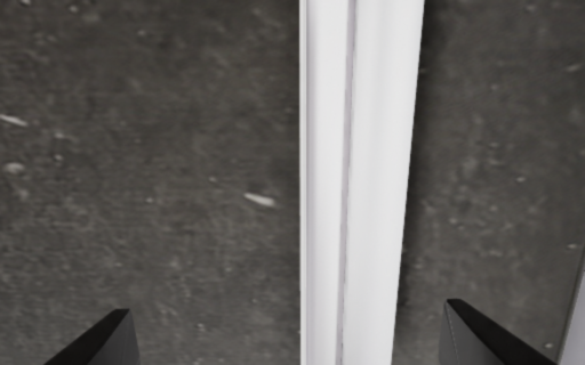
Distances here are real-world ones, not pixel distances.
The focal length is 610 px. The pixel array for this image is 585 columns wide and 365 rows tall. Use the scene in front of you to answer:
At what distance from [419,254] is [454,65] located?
0.102 meters

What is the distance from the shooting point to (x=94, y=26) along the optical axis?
0.847ft

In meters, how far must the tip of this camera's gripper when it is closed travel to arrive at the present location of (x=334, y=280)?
0.120

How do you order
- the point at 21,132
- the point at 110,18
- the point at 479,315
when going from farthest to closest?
the point at 21,132, the point at 110,18, the point at 479,315

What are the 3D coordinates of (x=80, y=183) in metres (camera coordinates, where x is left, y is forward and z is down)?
(0.101, 0.293, 0.000)

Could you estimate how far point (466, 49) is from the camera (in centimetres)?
26.8

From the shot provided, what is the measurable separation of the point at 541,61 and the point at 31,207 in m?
0.248

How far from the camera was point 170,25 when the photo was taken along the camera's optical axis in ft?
0.849

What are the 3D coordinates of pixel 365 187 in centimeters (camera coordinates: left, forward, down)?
(-2.7, 22.4, 0.2)

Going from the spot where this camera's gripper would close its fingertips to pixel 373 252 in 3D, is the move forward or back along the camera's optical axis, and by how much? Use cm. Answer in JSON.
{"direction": "forward", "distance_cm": 12.3}

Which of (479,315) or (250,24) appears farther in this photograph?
(250,24)

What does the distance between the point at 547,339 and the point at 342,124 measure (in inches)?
8.82

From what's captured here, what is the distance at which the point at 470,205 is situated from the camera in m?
0.306

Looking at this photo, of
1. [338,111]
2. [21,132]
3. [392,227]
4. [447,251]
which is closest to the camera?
[338,111]

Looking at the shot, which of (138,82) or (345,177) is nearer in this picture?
(345,177)

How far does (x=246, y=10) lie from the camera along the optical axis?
0.842 ft

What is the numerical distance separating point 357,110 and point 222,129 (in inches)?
3.58

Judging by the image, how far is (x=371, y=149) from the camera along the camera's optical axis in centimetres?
21.7

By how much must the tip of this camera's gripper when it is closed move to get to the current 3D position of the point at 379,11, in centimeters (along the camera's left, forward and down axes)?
(-2.8, 7.9, -8.2)

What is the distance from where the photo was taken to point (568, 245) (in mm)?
319

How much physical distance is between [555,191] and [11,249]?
0.899 feet

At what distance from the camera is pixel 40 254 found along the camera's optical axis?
312 millimetres

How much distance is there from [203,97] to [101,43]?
0.049 metres

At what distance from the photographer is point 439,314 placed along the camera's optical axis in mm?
339

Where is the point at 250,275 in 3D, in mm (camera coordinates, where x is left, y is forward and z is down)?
(22, 322, 49)

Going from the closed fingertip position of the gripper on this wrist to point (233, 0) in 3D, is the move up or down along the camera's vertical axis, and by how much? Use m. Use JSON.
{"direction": "up", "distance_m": 0.103}

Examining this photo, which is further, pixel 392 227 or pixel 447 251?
pixel 447 251
